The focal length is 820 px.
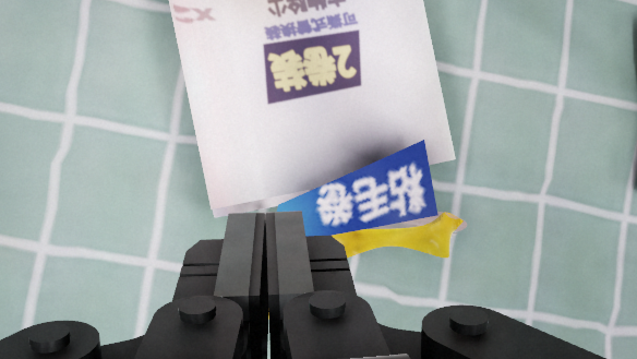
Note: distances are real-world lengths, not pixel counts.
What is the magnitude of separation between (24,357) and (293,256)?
45 millimetres

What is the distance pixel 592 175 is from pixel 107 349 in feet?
0.933

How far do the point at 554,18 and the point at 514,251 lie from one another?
102 millimetres

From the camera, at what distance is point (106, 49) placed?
0.312 meters

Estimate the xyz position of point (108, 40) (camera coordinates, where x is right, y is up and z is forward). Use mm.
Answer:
(-79, 52, 312)

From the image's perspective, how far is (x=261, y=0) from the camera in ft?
0.912

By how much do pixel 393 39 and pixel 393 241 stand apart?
0.234 ft

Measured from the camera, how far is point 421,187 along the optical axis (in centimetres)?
28.0

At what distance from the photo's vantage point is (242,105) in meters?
0.277

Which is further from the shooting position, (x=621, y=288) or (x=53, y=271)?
(x=621, y=288)

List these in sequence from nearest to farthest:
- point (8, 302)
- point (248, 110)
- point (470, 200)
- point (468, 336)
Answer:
point (468, 336)
point (248, 110)
point (8, 302)
point (470, 200)

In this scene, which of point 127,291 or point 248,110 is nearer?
point 248,110

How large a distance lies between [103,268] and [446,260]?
5.37 inches

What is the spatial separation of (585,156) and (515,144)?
0.106ft

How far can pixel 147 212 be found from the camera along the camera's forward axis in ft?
1.022

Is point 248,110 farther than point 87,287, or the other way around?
point 87,287

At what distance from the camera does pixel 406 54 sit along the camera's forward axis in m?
0.289

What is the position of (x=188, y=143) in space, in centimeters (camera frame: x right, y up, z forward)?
(-5.0, 1.4, 31.7)

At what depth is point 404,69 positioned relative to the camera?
0.947ft

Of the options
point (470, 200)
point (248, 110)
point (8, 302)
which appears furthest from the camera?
point (470, 200)

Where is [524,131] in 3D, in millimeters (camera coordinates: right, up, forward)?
(87, 20, 348)

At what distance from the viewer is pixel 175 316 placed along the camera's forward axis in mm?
110

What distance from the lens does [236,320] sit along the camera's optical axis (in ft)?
0.358
